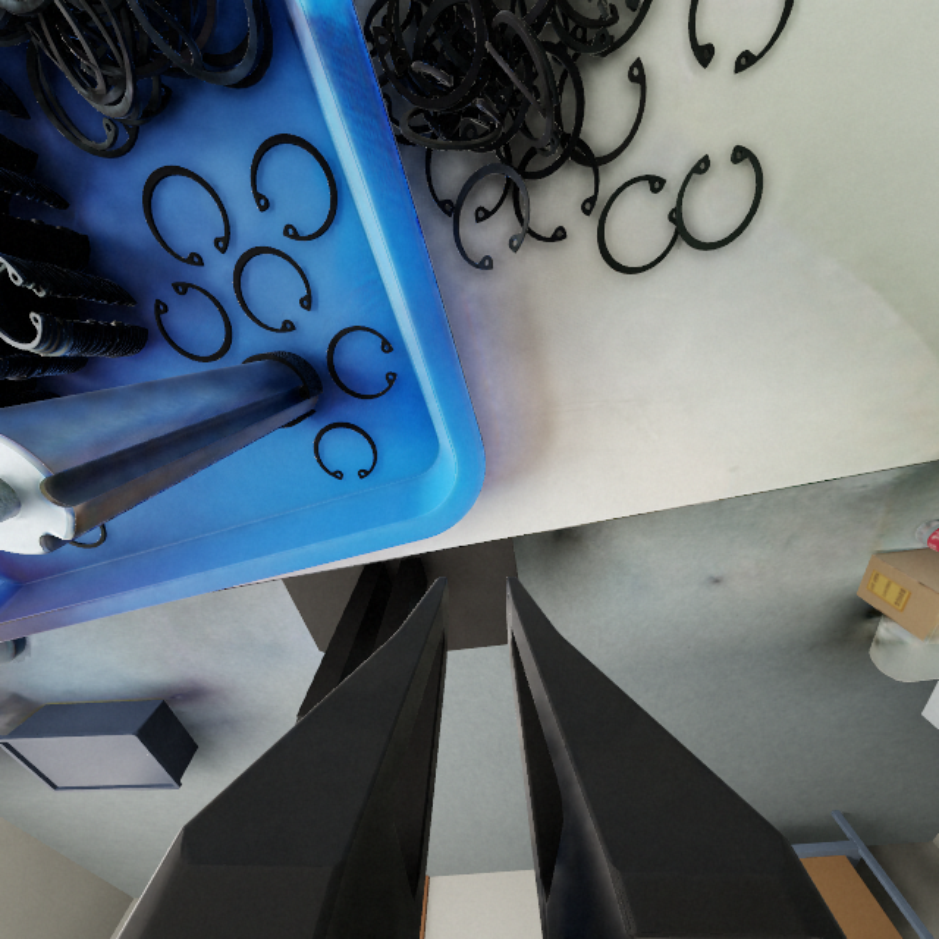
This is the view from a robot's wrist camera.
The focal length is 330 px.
### Which is nearer to the fingertips of the gripper, the black circlip at <330, 370> or the blue tray at <200, 128>?
black circlip

### Relative to the hand, does the circlip at <706, 160> fall on the left or right?
right

### how far left right up down to get on pixel <304, 379>
(in centimeters) Digits only. Positive means right and up.
[-8, 5]

### Sideways distance, fingertips to pixel <597, 260> (centimeters)? Digits only. Use signs: + is right.
6

